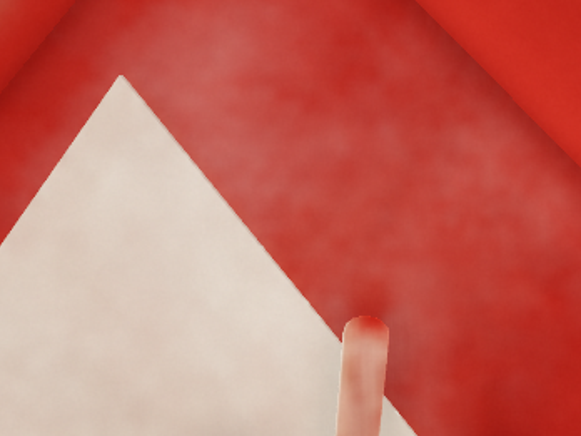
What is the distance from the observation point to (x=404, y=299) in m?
0.074

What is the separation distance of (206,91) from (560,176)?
47mm

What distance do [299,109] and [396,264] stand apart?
0.024 metres

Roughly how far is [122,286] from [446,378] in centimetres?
4.6

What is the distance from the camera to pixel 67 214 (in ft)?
0.249

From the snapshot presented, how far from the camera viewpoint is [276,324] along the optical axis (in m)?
0.076

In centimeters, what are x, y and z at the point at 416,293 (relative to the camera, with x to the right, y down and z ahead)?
(1.7, 1.0, 7.3)

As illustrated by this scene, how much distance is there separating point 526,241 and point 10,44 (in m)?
0.067

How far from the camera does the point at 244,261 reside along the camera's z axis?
7.4 cm

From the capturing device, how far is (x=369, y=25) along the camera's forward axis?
0.216ft

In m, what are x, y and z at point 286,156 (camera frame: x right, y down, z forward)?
(0.000, -0.008, 0.071)

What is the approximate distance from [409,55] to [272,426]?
54 millimetres

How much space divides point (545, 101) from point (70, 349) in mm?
69

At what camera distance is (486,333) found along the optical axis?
7.3 centimetres

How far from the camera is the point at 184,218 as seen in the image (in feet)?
0.242

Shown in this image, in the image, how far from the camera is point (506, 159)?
2.64 inches

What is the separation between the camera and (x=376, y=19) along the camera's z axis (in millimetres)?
65

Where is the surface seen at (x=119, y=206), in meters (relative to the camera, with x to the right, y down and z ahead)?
(-0.021, -0.002, 0.075)
